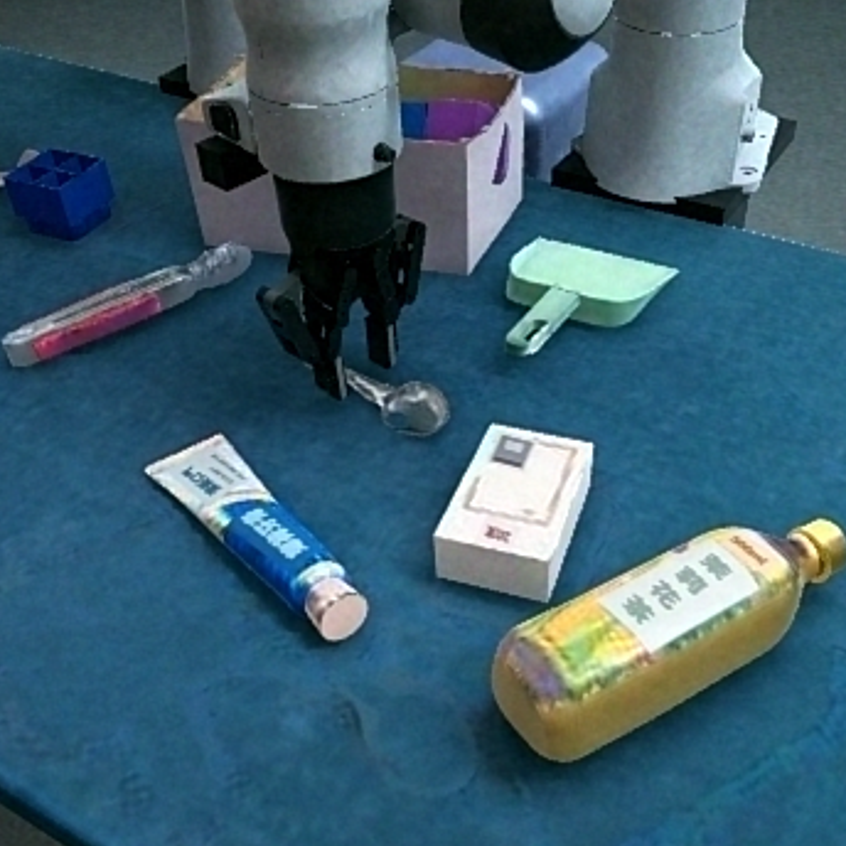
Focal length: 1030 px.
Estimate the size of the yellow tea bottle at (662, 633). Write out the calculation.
Actual size: about 19.7 cm
Edges: (504, 713), (818, 556)
Size in the image = sqrt((818 - 504)^2 + (713 - 556)^2) = 351 px
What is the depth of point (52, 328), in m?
0.791
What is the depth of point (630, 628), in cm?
50.7
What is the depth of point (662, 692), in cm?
51.2
